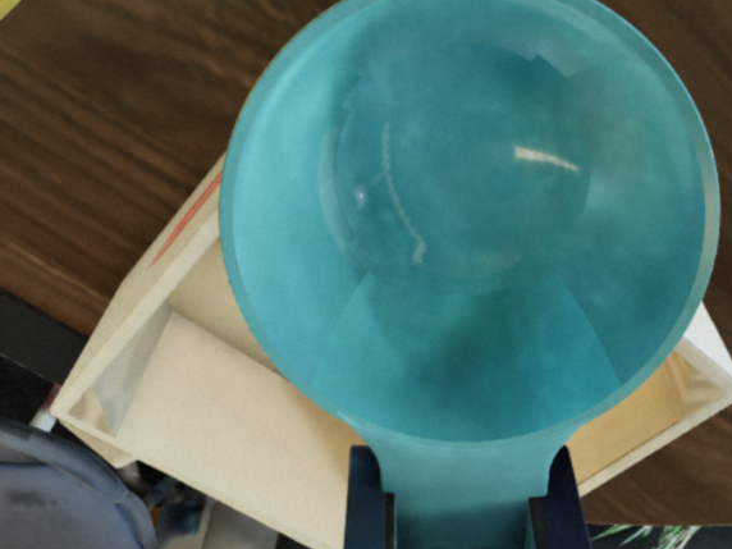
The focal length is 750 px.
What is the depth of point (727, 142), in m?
0.22
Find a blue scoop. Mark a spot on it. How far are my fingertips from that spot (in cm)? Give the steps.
Where the fingertips would meet: pixel (457, 488), depth ≈ 11.7 cm
Blue scoop: pixel (430, 286), depth ≈ 12.3 cm
Ahead = object depth − fingertip depth = 12.3 − 11.7 = 0.6 cm
Right of the fingertips ≈ -0.4 cm
Down from the fingertips ≈ -3.2 cm
Total distance = √(ahead² + right² + down²) = √(0.6² + (-0.4)² + (-3.2)²) = 3.3 cm
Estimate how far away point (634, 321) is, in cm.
10.3
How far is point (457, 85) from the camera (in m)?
0.12
